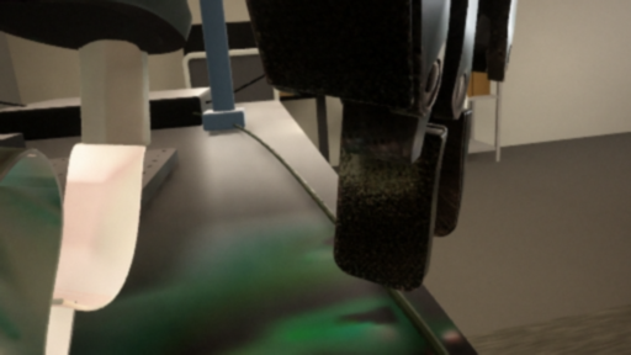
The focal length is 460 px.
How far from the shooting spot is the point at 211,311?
0.614ft

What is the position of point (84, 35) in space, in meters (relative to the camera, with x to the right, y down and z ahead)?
(-0.110, -0.068, 0.217)

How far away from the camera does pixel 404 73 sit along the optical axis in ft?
0.200

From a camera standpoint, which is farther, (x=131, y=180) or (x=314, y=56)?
(x=131, y=180)

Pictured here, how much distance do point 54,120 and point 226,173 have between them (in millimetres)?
471

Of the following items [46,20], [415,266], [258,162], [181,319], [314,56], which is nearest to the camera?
[314,56]

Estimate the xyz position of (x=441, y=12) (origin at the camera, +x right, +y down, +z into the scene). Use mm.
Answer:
(17, -23, 62)

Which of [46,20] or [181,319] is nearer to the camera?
[181,319]

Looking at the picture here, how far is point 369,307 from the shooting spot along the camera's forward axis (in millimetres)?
182

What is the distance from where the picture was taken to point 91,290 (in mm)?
182

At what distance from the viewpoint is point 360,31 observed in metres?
0.060

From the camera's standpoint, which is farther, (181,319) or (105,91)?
(105,91)

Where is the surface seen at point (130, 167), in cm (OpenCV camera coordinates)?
(-8.7, -0.5, 21.3)

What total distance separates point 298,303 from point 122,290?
8.5 cm

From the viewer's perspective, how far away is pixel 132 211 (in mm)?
204

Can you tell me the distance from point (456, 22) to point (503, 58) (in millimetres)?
39

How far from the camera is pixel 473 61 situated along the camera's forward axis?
12.9 centimetres

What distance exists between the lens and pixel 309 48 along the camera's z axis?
6.6 centimetres

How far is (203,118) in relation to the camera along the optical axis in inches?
25.73

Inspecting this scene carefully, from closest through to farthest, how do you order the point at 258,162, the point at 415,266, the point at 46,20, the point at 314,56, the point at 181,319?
1. the point at 314,56
2. the point at 415,266
3. the point at 181,319
4. the point at 46,20
5. the point at 258,162

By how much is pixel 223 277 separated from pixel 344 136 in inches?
5.81

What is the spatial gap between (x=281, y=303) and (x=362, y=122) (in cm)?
12.3

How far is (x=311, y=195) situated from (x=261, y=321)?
0.153 m
